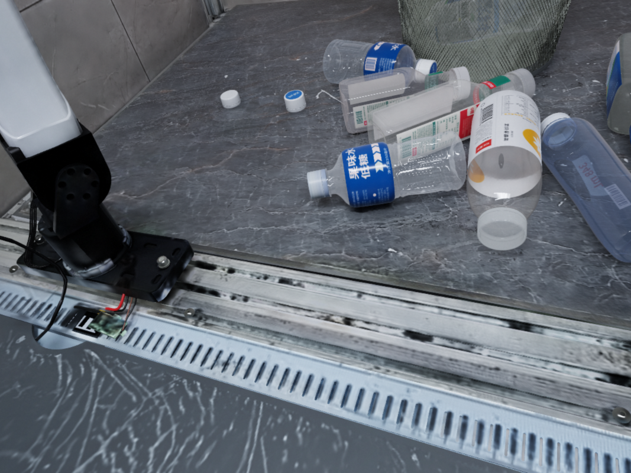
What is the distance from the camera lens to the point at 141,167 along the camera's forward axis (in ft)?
2.100

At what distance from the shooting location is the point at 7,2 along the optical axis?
31.7 cm

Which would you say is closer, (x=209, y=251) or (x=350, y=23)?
(x=209, y=251)

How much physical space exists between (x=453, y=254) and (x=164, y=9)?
0.858 m

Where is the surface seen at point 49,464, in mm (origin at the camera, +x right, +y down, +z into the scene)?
(-211, 181, 352)

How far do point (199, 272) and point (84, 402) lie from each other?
15.9cm

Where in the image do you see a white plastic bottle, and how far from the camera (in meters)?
(516, 177), 0.401 meters

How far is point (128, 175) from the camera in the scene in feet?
2.071

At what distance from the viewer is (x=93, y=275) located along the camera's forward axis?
1.491 feet

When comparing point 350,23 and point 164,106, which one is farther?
point 350,23

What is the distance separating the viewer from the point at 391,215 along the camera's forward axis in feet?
1.586

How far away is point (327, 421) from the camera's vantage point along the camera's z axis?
1.108 feet

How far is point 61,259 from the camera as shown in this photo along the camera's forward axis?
1.584ft

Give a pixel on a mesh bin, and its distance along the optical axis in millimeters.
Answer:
(543,60), 608 millimeters

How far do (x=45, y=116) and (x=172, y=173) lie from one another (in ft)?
0.842

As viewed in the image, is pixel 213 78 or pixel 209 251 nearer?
pixel 209 251

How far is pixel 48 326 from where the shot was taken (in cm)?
43.7

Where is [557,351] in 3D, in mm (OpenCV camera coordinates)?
(187, 89, 351)

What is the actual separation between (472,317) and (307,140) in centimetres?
33.0
